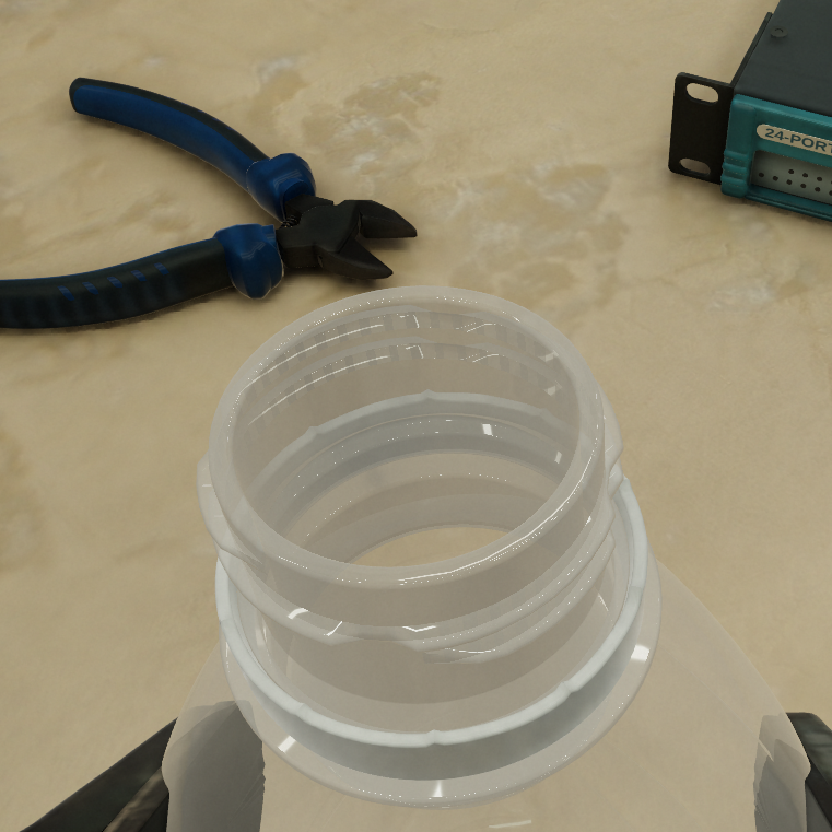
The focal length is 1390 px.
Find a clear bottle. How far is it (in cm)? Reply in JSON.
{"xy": [400, 681], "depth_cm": 8.8}
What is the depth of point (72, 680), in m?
0.377
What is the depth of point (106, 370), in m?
0.443
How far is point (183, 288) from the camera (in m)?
0.452
